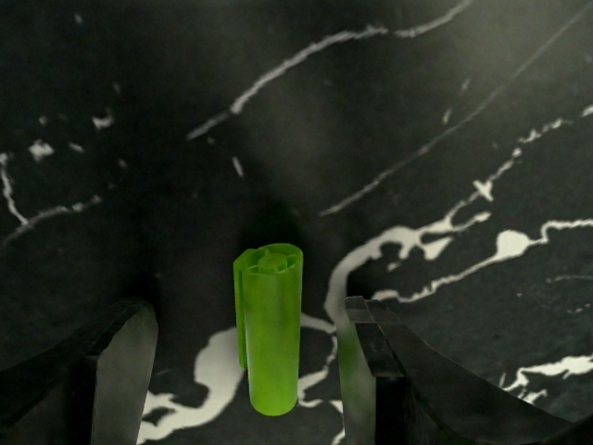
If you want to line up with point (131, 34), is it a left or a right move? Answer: Left, that's it.
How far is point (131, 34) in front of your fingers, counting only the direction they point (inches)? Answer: About 0.7 inches along the axis.
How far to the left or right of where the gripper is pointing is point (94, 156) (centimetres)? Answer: It comes to 2.9 centimetres to the left.
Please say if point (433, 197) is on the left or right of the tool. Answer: Right, that's it.
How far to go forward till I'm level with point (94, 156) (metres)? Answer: Around 0.012 metres to go.
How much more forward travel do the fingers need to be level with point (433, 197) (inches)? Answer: Roughly 0.4 inches.
